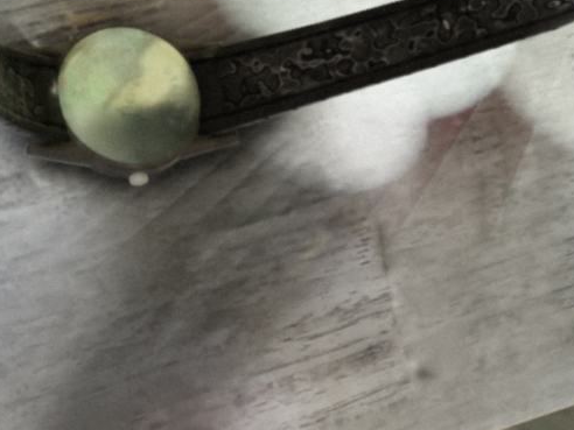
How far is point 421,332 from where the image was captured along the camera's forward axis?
418mm

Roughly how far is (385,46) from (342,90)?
17mm

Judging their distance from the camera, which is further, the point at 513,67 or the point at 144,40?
the point at 513,67

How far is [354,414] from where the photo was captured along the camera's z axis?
0.403 m

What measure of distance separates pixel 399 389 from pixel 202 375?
0.058 metres

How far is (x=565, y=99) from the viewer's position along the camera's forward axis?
46.0cm

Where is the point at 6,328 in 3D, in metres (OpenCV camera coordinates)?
(-0.074, 0.030, 0.377)

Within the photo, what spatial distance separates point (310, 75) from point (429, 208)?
0.062m

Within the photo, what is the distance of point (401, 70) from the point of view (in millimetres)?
388

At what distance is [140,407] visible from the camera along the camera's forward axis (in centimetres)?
38.3

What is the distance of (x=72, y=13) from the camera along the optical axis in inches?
16.19

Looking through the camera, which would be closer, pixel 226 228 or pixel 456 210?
pixel 226 228

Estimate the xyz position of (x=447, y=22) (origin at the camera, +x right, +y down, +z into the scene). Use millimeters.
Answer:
(43, -52, 387)

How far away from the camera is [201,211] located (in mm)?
406

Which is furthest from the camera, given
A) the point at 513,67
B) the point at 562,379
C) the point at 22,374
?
the point at 513,67

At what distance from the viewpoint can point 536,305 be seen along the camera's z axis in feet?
1.422

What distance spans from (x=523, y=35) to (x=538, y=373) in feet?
0.347

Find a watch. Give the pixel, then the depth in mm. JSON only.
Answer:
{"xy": [102, 110], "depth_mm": 390}
